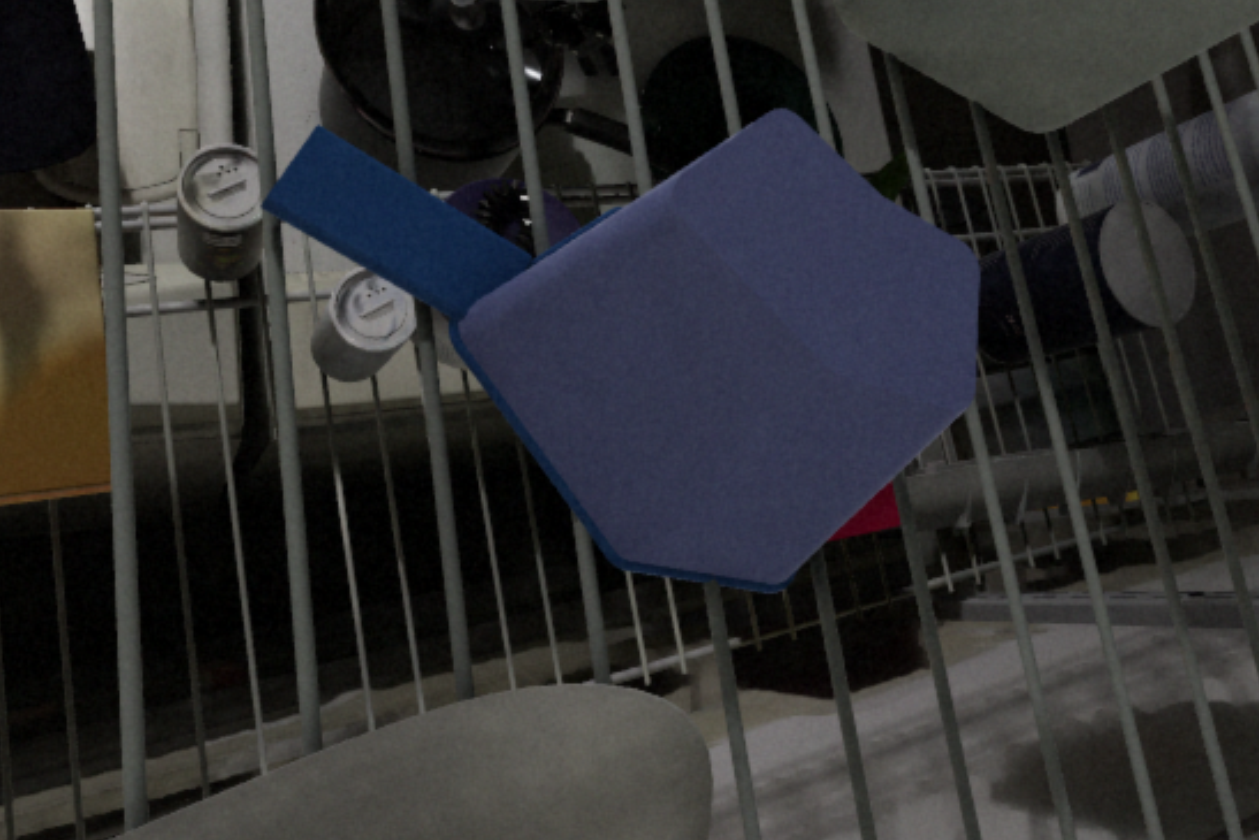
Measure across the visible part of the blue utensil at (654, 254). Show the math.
Actual size ≈ 7.7 cm
Endpoints: (497, 409), (796, 115)
Apparent size = √((796 - 497)² + (409 - 115)²) = 419 px
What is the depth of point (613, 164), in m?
1.009
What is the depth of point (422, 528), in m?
1.718
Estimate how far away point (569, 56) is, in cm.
102.0
